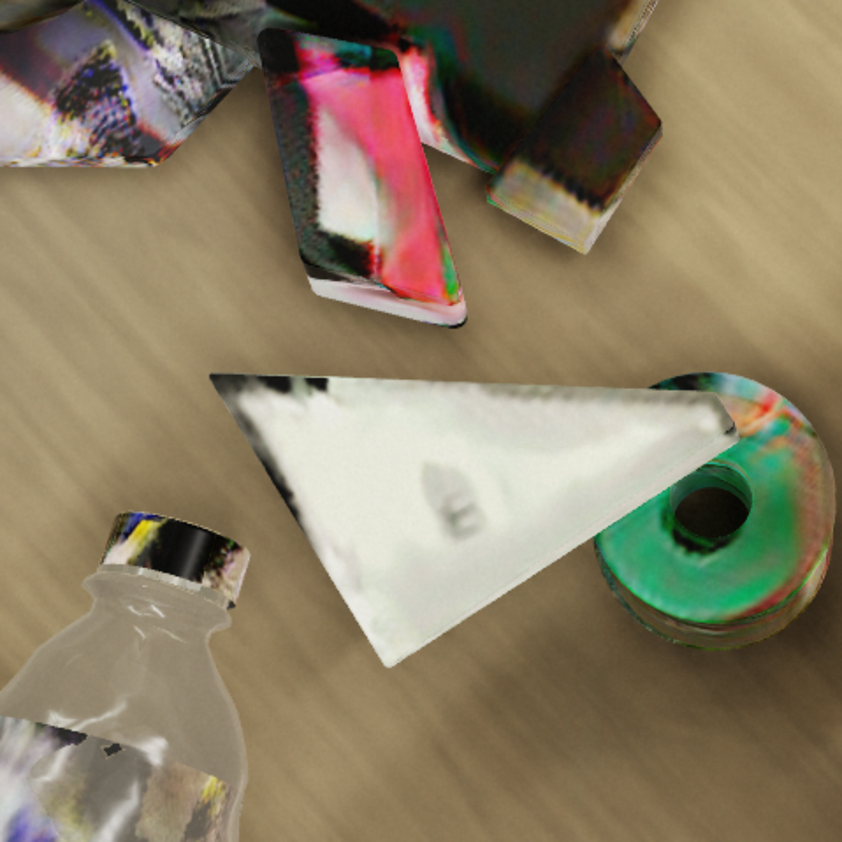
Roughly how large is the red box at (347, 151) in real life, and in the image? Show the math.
True size ≈ 7.0 cm
Endpoints: (315, 35), (392, 314)
Apparent size = √((392 - 315)² + (314 - 35)²) = 289 px
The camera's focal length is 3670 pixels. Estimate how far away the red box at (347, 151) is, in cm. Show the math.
Distance from the camera = focal length × true size / apparent size = 3670 × 7.0 / 289 = 88.9 cm
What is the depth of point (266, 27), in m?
0.90
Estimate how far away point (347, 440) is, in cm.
82.9
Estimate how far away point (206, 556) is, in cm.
82.6
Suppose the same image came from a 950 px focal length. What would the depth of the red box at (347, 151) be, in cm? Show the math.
Distance from the camera = focal length × true size / apparent size = 950 × 7.0 / 289 = 23.0 cm
